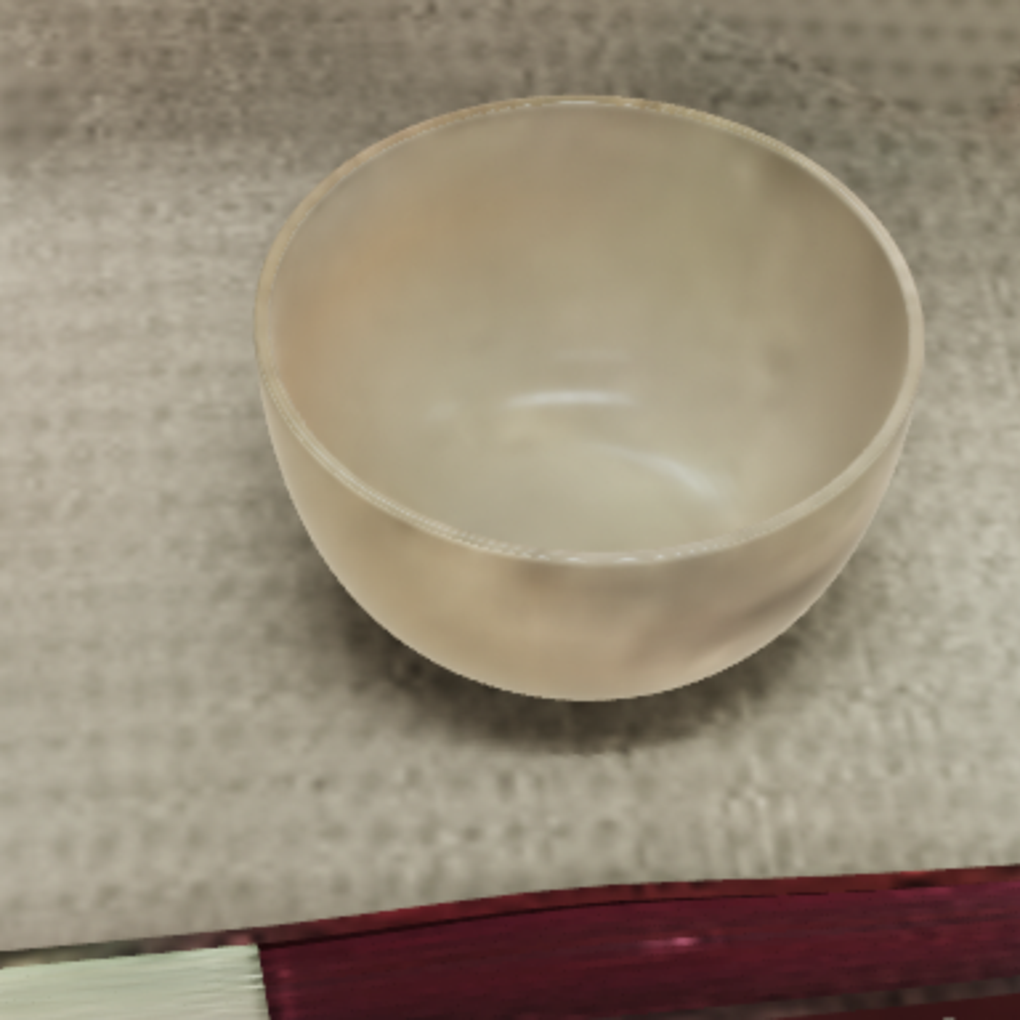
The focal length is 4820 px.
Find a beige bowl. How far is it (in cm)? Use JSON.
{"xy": [686, 328], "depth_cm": 89.4}
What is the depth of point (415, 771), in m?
0.84
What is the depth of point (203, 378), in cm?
90.9
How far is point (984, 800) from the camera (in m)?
0.85
